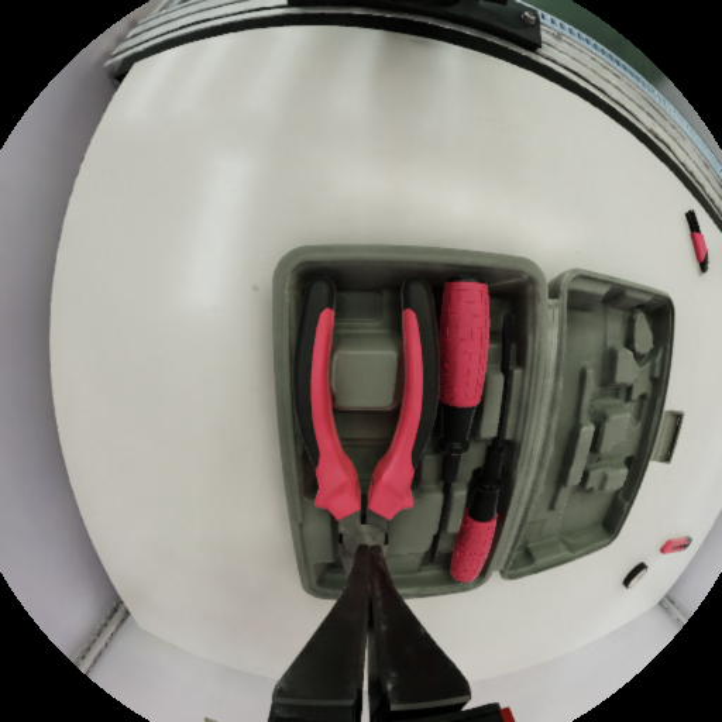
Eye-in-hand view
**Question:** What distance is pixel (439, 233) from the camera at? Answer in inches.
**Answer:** 5.1 inches

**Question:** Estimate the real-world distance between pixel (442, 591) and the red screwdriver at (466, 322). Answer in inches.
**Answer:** 6.6 inches

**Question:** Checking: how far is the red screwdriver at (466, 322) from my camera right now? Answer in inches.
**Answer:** 4.3 inches

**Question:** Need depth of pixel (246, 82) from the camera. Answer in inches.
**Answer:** 4.4 inches

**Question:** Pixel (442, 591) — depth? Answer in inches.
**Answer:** 5.4 inches

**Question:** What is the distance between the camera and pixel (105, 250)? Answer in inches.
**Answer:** 5.0 inches

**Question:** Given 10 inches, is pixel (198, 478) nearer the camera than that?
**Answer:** Yes

